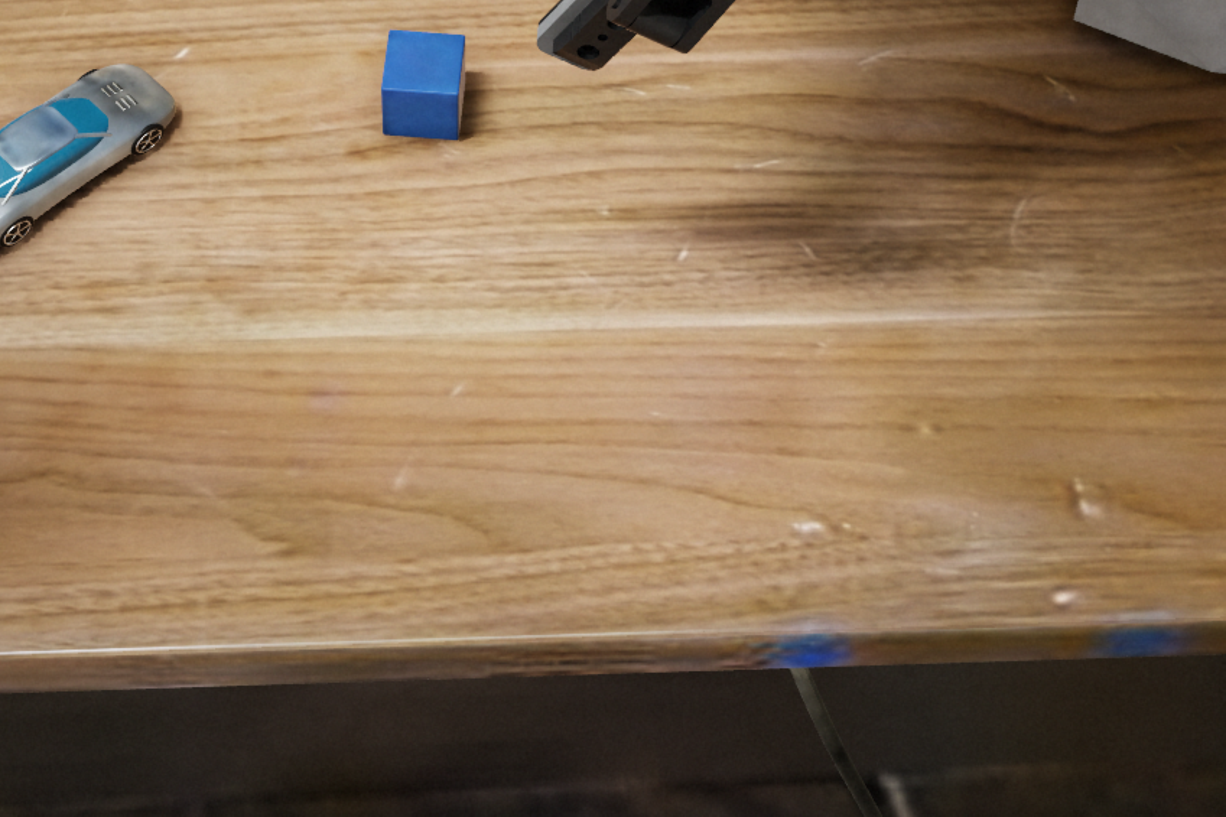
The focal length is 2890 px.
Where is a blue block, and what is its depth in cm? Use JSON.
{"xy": [432, 68], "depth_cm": 94.1}
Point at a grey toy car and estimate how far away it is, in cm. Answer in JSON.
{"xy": [119, 95], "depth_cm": 95.0}
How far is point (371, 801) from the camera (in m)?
1.761
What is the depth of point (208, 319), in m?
0.916
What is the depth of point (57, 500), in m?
0.879
